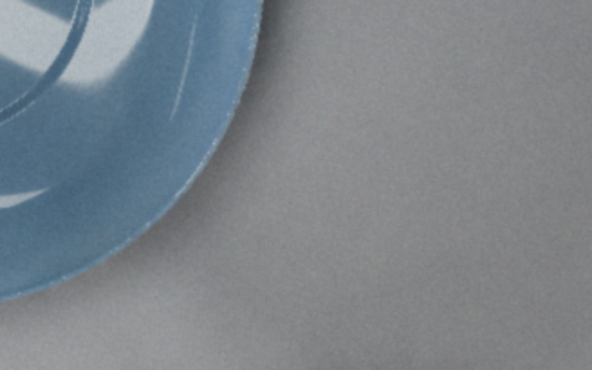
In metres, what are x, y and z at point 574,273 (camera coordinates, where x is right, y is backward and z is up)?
(0.040, -0.178, -0.013)

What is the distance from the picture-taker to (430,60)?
167 millimetres

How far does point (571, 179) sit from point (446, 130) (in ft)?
0.062

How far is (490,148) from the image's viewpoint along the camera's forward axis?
0.171 m

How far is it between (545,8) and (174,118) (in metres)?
0.051

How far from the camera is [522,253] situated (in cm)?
17.7

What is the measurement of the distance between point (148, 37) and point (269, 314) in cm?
4.5

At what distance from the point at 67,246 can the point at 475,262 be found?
2.25 inches

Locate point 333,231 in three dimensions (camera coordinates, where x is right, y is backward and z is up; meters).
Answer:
(0.005, -0.176, -0.007)

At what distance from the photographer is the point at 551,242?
176 mm

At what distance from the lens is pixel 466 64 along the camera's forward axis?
0.167m

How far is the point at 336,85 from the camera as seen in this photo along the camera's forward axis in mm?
168

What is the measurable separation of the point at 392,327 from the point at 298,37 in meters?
0.046

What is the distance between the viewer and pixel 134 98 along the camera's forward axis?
165 millimetres

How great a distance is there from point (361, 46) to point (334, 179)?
0.019 metres

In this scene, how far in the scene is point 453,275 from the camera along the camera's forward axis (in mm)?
178

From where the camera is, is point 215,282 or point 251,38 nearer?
point 251,38

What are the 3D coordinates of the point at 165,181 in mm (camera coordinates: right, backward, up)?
(-17, -164, 0)

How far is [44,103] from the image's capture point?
0.166 meters

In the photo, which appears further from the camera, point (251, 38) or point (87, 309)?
point (87, 309)
